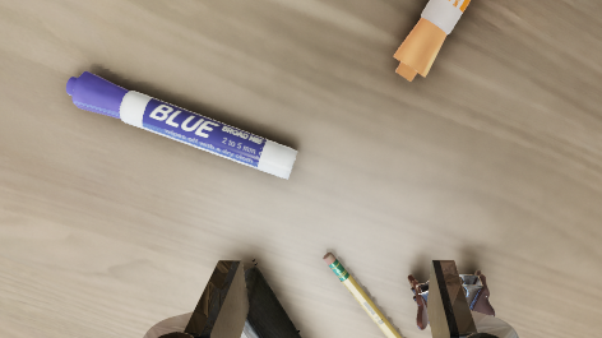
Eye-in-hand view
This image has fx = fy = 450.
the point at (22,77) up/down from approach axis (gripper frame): 4.7 centimetres up
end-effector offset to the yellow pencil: 1.3 centimetres to the right, 9.5 centimetres down, 9.9 centimetres forward
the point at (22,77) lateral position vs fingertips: 17.2 centimetres to the left
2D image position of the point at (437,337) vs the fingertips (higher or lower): lower
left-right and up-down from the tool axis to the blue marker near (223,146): 6.4 centimetres to the left, 1.5 centimetres up
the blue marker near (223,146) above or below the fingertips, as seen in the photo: above
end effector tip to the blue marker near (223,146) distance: 11.8 centimetres
